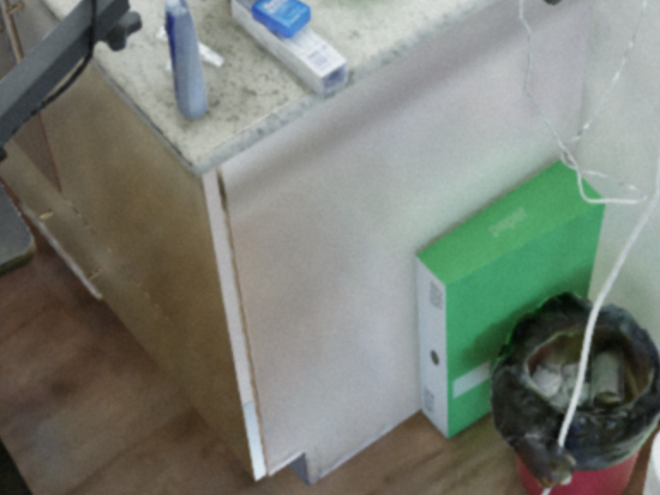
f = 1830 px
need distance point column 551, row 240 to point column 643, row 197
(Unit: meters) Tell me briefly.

Roughly 0.15 m.

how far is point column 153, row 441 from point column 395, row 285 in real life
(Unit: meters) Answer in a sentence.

The distance is about 0.50 m.

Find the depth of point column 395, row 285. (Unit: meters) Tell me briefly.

Around 2.31 m.

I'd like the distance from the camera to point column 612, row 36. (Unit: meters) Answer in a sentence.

I'd estimate 2.16 m.

